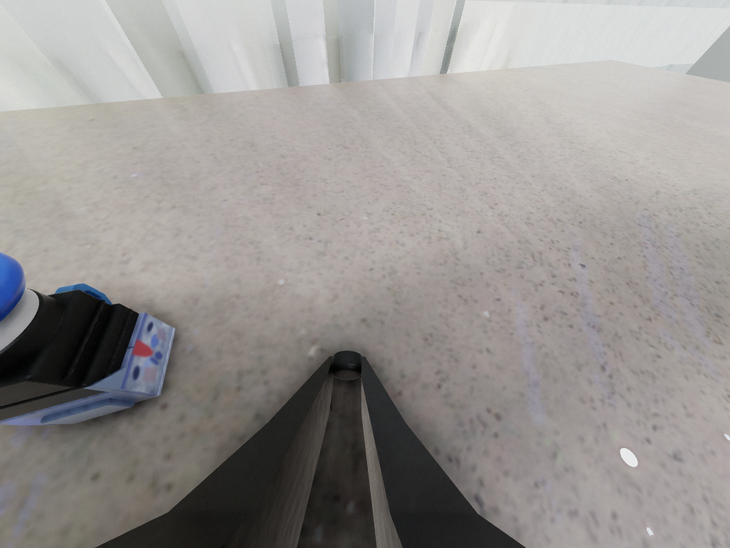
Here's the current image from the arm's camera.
the surface at (677, 315) distance from lens:
12.9 centimetres.
the surface at (345, 204) distance from lens:
18.3 centimetres.
the black cap seen at (346, 359) distance from lens:
8.9 centimetres.
the surface at (222, 349) distance from lens:
10.9 centimetres.
